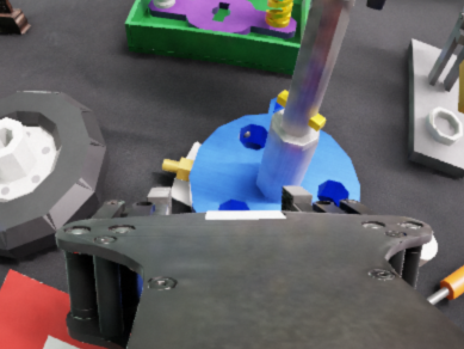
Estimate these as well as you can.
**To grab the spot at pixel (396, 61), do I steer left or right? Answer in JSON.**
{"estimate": "right"}

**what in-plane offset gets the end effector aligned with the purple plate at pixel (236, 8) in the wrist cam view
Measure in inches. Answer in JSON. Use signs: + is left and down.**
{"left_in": -0.9, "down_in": -4.9}

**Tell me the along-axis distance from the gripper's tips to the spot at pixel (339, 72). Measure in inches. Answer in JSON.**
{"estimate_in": 6.2}

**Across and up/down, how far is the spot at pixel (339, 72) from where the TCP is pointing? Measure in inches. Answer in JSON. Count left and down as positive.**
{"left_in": -4.1, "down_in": -2.8}

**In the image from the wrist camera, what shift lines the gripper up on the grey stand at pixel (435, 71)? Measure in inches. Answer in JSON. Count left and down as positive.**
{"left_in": -7.0, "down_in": -3.0}

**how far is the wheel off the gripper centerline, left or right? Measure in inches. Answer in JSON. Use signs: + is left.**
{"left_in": 4.5}

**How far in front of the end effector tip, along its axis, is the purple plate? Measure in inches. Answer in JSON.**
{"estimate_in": 6.8}

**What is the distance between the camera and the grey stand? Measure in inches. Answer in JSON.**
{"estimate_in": 10.6}

